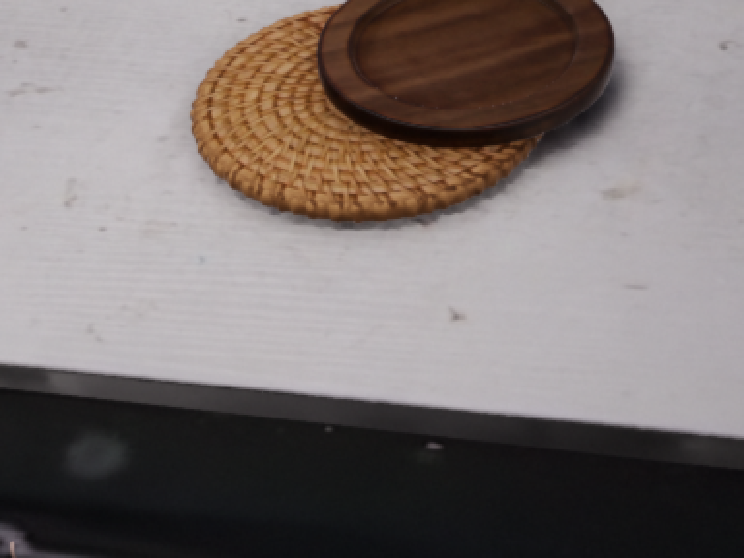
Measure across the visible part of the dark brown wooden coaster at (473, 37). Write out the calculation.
True size ~ 9.0 cm
Edge pixels: (315, 56), (613, 56)
Size in the image = 613 - 315 = 298 px
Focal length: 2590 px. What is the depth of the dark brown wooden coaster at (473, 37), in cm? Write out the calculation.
Depth = focal length * true size / size in the image = 2590 * 9.0 / 298 = 78.2 cm
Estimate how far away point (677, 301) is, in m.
0.711
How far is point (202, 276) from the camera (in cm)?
74.0
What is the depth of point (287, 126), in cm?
78.1
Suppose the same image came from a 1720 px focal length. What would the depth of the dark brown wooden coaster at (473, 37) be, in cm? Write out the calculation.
Depth = focal length * true size / size in the image = 1720 * 9.0 / 298 = 51.9 cm
